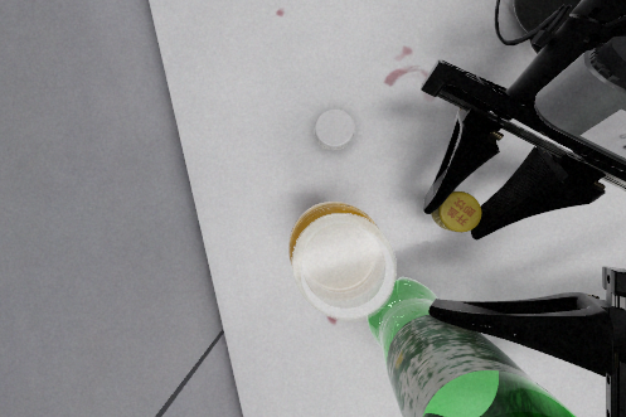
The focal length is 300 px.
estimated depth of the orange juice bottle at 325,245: 12.3 cm
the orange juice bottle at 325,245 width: 4.2 cm
